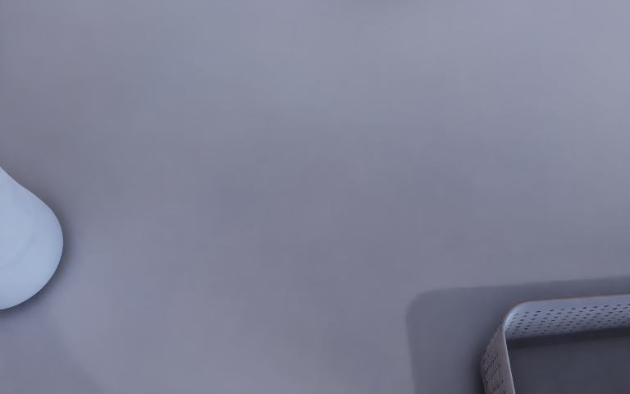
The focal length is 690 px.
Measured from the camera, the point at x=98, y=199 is 38.4 cm away.
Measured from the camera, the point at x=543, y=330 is 34.6 cm away.
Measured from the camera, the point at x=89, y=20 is 43.5 cm away.
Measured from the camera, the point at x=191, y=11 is 44.2 cm away.
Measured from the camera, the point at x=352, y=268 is 37.2 cm away.
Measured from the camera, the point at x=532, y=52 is 43.9 cm away.
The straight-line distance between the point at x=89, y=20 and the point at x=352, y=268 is 22.9 cm.
